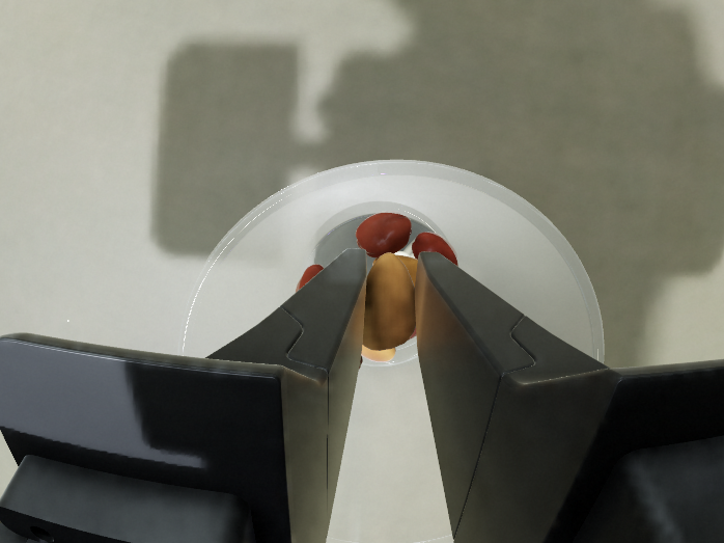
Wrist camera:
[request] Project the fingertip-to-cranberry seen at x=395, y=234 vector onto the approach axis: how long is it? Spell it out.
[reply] Three centimetres.
